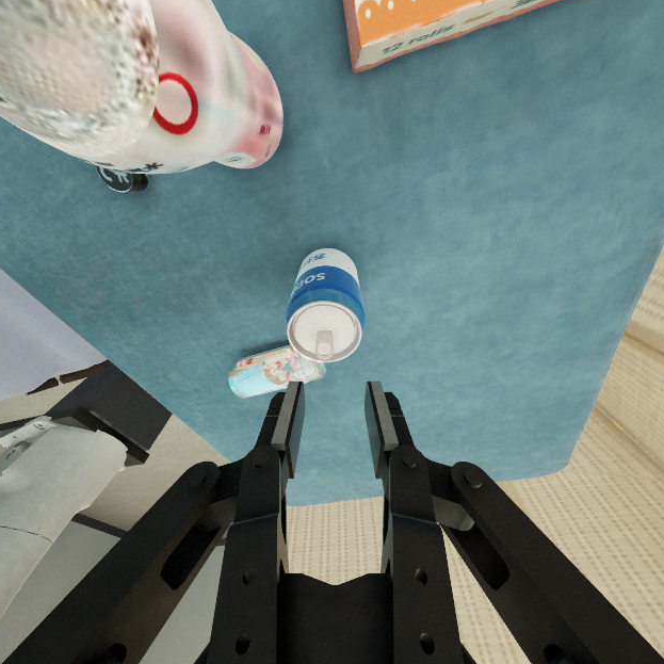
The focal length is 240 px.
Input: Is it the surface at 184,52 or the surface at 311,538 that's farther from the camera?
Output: The surface at 311,538
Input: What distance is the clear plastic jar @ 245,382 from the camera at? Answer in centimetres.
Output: 29.9 centimetres
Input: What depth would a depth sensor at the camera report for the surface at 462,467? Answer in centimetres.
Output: 7.7 centimetres
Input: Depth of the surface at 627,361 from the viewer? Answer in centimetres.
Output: 66.6 centimetres
